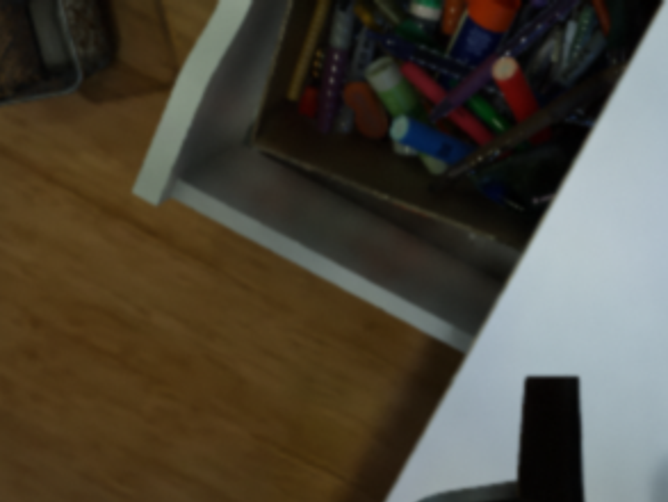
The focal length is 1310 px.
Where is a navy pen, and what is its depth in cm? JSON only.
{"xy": [445, 65], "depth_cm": 75.6}
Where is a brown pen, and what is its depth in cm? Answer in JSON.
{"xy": [498, 142], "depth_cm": 75.9}
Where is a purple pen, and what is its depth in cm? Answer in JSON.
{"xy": [525, 35], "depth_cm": 74.0}
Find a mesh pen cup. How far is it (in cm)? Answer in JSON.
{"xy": [60, 39], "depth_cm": 119.9}
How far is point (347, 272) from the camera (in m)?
0.757
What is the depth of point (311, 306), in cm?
126.0
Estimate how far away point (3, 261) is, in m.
1.283
